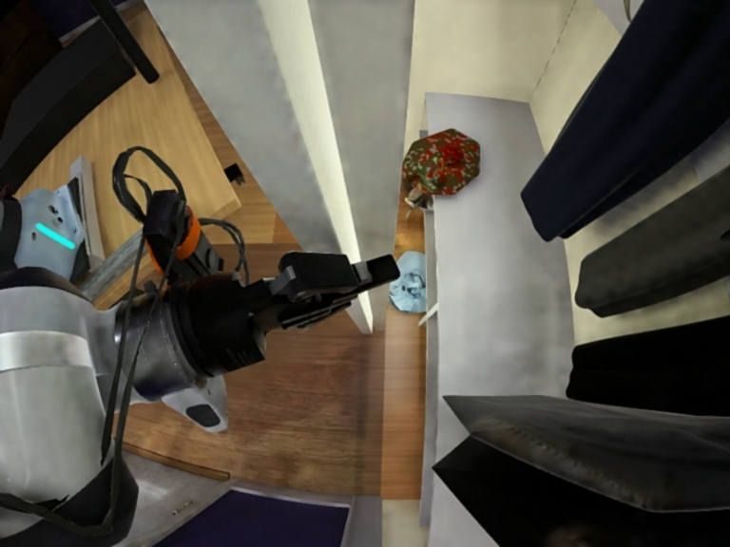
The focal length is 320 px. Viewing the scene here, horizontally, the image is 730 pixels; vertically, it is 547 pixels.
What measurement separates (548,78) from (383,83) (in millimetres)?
997

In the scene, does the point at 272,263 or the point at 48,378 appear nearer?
the point at 48,378

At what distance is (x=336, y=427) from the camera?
1.098 metres

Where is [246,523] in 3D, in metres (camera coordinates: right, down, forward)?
(-0.361, 0.763, 0.738)

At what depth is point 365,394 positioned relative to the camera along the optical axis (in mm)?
1127

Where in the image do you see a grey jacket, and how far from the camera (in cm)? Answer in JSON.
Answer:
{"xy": [700, 219], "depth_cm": 25.8}

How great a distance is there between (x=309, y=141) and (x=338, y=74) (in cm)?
4.0

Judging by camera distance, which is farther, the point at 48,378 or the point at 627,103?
the point at 627,103

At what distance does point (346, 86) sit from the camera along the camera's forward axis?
119 millimetres

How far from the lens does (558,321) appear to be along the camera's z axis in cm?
73.6

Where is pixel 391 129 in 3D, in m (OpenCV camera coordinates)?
(0.013, -0.069, 0.145)

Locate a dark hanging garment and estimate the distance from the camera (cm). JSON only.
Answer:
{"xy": [666, 453], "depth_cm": 9.9}

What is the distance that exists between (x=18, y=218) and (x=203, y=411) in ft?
1.256

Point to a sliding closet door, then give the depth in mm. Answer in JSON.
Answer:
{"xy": [373, 106], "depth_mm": 130}

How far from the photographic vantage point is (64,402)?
10.9 cm

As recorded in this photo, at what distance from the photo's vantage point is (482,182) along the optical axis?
0.849m

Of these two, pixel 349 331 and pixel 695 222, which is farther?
pixel 349 331

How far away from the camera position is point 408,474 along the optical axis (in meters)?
1.036

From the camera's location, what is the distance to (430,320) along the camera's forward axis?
3.152 feet

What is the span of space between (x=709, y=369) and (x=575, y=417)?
258 mm
